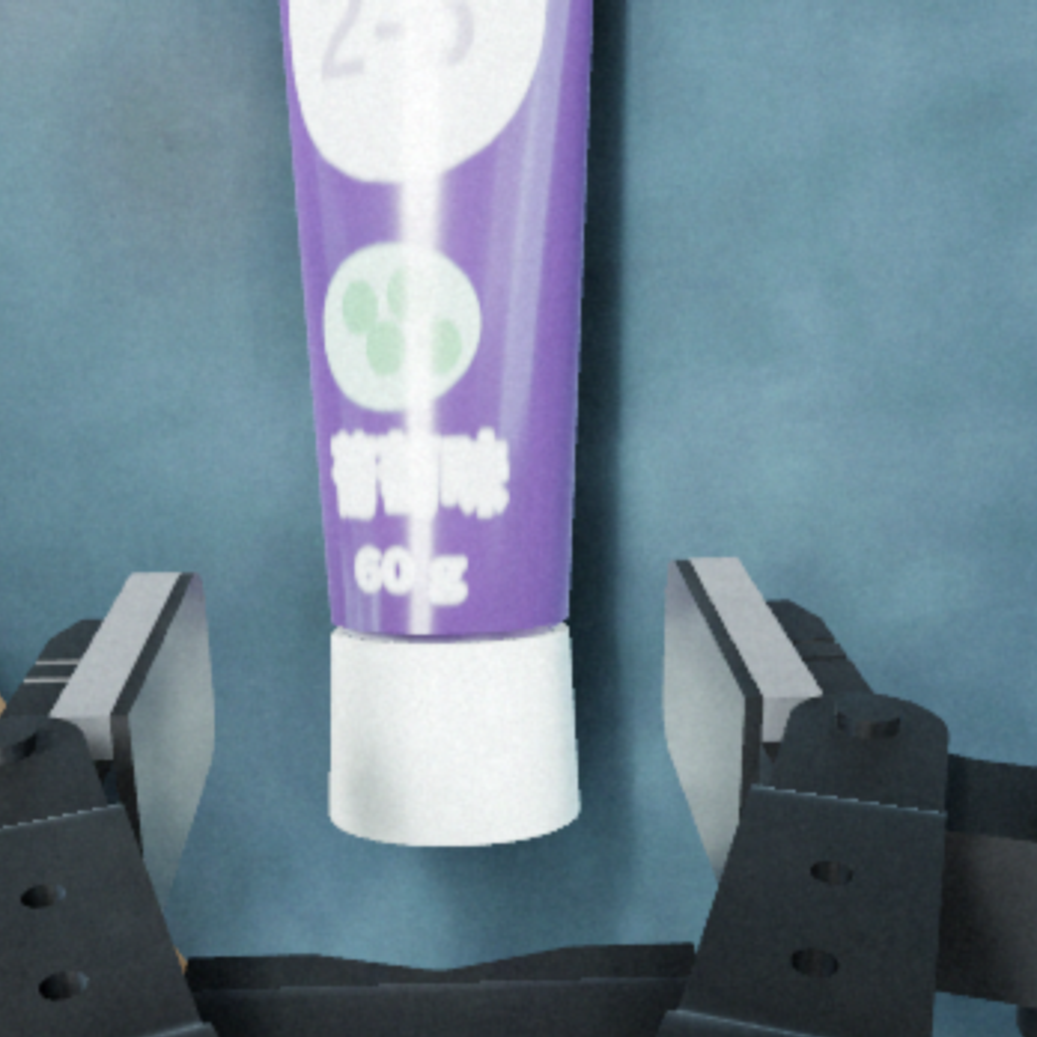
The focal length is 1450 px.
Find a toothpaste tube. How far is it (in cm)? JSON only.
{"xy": [415, 120], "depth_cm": 18.1}
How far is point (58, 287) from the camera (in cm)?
22.2
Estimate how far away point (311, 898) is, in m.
0.226
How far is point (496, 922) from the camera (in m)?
0.220
